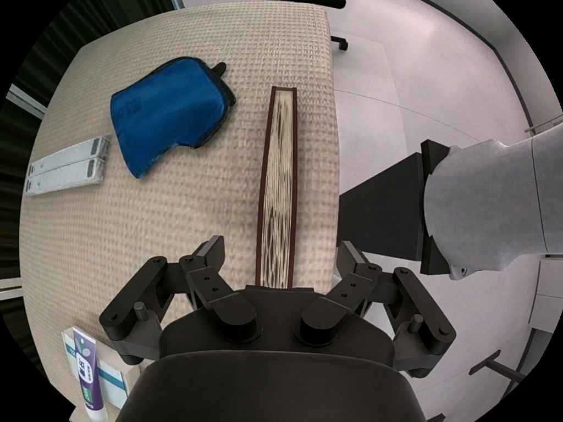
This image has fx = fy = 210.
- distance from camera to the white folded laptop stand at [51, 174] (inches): 6.7
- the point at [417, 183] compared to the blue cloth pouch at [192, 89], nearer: blue cloth pouch at [192, 89]
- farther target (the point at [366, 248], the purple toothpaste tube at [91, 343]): point at [366, 248]
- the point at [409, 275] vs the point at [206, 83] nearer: point at [409, 275]
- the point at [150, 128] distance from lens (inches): 7.1
